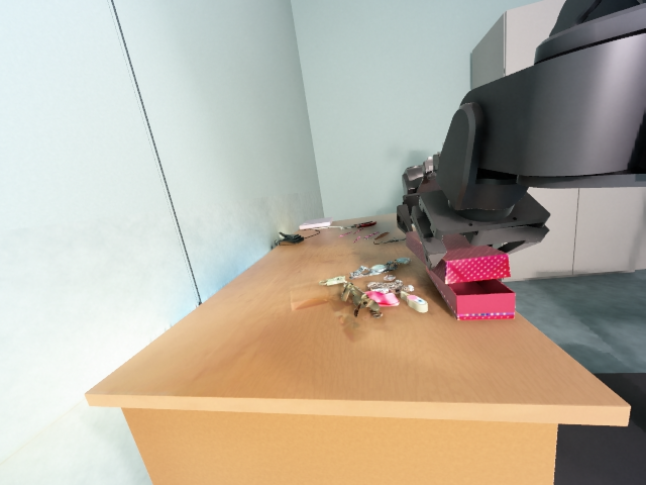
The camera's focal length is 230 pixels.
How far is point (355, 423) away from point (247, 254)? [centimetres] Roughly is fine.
64 centimeters
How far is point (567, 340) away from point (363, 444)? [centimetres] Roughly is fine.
153 centimeters
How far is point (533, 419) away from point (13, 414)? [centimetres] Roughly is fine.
51 centimeters
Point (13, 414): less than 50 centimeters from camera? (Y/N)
Y
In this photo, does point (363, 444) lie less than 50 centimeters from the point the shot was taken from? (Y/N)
Y
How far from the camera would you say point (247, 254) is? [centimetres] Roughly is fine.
79 centimeters
